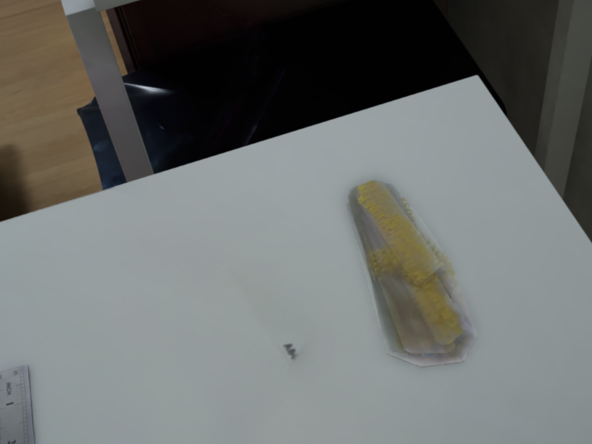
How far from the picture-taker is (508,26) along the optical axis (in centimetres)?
140.3

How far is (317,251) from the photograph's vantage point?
1.966 feet

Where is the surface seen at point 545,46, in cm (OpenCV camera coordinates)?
(35.3, -24.8, 129.8)

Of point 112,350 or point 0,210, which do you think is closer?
point 112,350

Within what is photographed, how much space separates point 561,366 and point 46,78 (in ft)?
5.330

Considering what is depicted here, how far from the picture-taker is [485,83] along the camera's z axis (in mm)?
1266

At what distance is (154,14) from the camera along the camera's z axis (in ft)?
4.335

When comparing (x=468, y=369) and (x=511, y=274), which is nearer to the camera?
(x=468, y=369)

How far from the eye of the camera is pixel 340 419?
52.5 cm

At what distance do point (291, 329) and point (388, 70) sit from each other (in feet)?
2.627

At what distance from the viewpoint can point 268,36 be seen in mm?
1372

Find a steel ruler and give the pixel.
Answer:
(7, 443)

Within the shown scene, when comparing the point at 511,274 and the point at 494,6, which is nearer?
the point at 511,274

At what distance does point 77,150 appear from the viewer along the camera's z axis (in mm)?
1816

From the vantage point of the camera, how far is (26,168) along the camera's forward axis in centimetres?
180.0

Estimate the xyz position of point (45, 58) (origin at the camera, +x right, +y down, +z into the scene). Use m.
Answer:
(-0.540, -0.352, 1.994)

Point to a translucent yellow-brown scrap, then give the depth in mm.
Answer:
(394, 233), 592 mm

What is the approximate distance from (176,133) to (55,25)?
0.929m

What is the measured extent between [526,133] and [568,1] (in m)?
0.458
